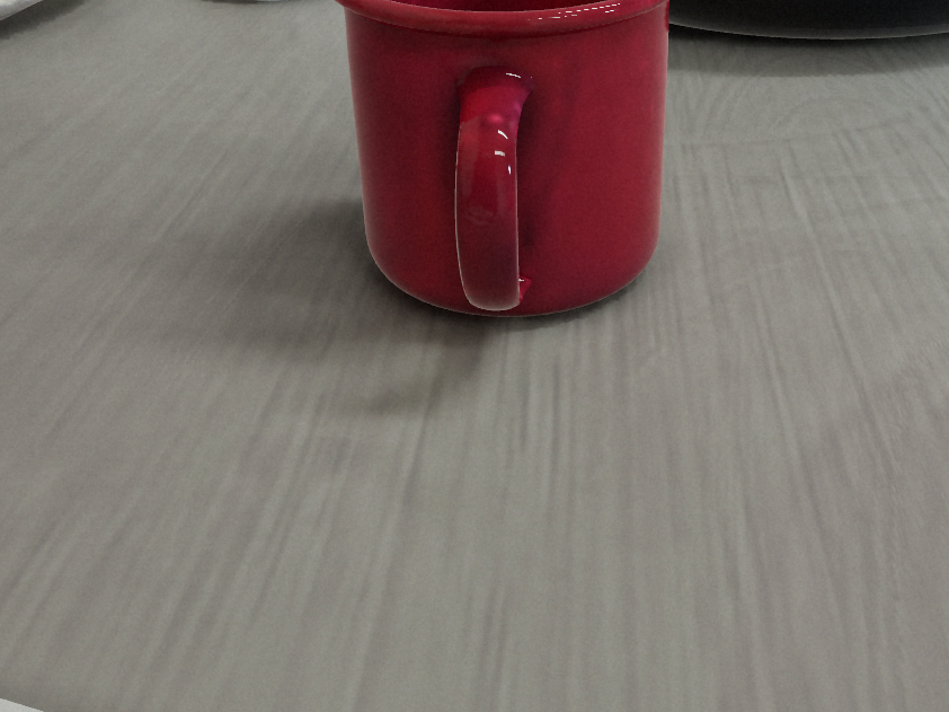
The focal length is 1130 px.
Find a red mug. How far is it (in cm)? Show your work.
Location: (524, 113)
Endpoints: (353, 120), (664, 120)
Span in pixels = 664 − 353 = 311 px
Actual span ≈ 7.7 cm
Depth = focal length × actual span / span in pixels = 1130 × 7.7 / 311 = 28.0 cm
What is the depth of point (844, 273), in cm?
29.9
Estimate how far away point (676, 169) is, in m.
0.36
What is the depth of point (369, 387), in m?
0.26
